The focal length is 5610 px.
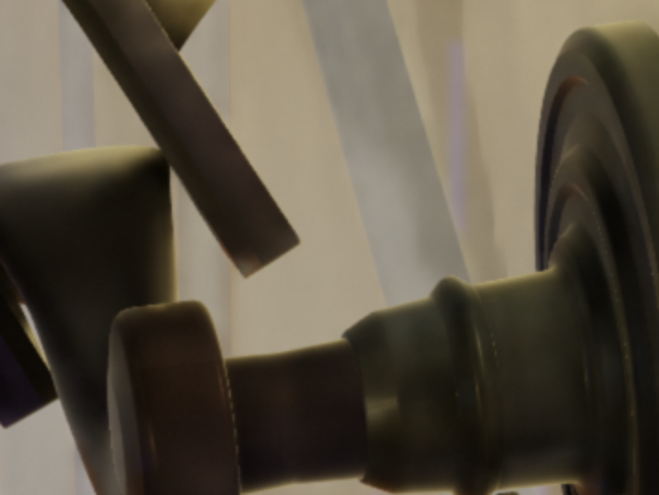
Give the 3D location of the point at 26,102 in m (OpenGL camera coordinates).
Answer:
(-0.063, 0.030, -1.170)

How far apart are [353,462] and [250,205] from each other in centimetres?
6.5

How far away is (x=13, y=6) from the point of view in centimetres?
117.2

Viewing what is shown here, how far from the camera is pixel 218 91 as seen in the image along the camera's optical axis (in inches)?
34.98

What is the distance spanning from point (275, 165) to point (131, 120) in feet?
0.586

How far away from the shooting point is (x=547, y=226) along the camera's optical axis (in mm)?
543

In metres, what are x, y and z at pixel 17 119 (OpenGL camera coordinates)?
(-0.067, 0.027, -1.197)

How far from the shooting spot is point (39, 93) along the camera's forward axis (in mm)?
1138

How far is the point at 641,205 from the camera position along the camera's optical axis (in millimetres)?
506

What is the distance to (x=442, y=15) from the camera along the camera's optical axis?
636 mm

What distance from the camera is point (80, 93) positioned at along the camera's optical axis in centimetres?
108.6

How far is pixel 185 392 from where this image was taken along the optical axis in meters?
0.512

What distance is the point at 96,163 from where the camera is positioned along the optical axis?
1.918ft

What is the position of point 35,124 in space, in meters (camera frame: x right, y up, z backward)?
(-0.060, 0.025, -1.155)

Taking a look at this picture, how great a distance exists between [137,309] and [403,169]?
190 millimetres

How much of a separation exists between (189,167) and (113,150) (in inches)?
0.66
